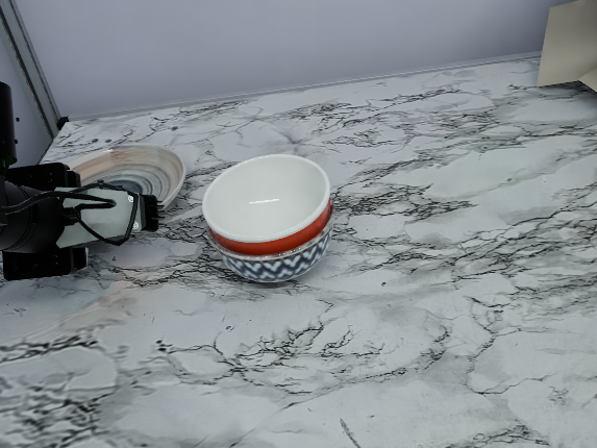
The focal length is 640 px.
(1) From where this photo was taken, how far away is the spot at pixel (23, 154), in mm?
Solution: About 938 mm.
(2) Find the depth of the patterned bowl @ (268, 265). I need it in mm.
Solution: About 553 mm.
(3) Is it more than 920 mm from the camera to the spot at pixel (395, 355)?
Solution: No.
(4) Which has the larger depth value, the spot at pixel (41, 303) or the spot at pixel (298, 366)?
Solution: The spot at pixel (41, 303).
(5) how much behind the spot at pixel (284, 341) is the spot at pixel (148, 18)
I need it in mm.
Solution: About 369 mm.
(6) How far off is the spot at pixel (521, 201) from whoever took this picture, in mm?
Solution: About 657 mm.
